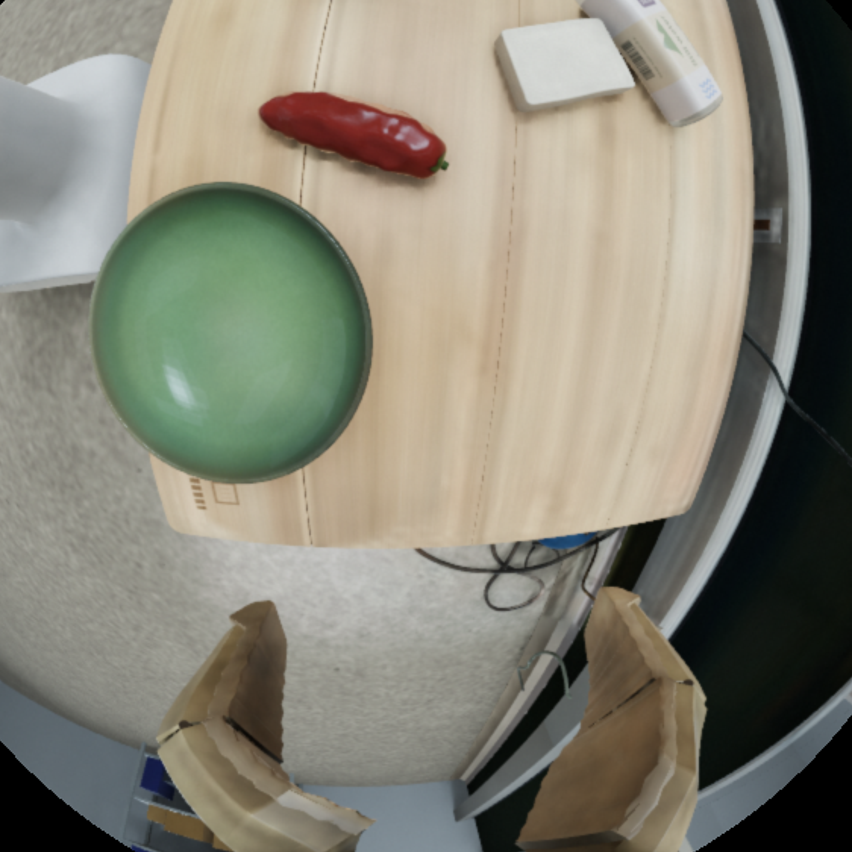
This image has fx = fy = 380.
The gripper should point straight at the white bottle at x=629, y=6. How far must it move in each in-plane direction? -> 16.8 centimeters right and 36.3 centimeters up
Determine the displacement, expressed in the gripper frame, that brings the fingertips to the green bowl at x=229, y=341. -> 14.5 centimeters left, 7.3 centimeters up and 16.6 centimeters forward
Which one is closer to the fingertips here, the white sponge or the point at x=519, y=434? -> The point at x=519, y=434
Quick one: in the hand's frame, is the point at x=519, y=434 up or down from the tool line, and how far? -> 1.5 centimeters down
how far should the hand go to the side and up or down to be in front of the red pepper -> 5.4 centimeters left and 22.1 centimeters up
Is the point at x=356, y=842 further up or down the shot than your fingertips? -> Down
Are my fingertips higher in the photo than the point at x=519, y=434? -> No
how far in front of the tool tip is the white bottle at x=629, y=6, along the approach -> Roughly 14.3 centimeters
